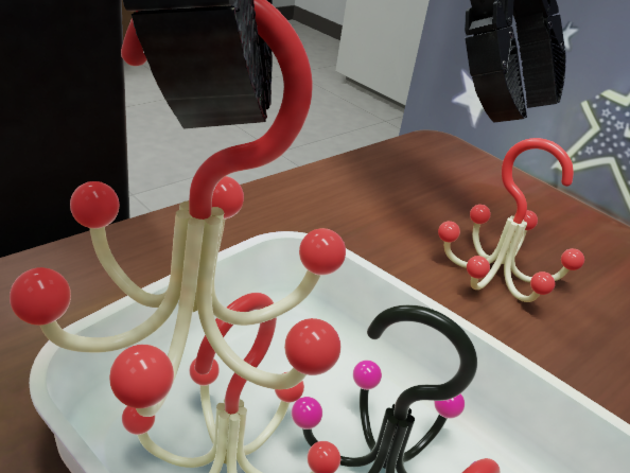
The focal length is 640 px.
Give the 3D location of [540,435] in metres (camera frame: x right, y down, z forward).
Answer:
(0.147, 0.130, 0.422)

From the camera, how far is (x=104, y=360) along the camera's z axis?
0.410 m

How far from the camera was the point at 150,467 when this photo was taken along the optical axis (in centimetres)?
38.6

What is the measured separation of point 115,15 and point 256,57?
0.405m

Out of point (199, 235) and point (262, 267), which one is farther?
point (262, 267)

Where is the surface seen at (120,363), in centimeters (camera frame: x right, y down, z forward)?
(-5.8, 3.8, 18.9)

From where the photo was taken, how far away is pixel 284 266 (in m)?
0.511

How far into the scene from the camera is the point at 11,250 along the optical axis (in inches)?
22.73

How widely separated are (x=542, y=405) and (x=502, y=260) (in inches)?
7.76

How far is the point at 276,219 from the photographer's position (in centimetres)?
63.8

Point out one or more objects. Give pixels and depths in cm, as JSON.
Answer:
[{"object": "black hook", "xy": [387, 458], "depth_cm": 38.3}]

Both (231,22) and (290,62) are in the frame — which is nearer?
(231,22)

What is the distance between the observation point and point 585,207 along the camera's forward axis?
0.744 meters

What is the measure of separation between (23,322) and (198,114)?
1.162 ft

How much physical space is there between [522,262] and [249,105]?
50.3 centimetres

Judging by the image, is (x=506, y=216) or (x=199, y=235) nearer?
(x=199, y=235)

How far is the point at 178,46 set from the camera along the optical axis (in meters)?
0.163

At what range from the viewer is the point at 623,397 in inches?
19.56
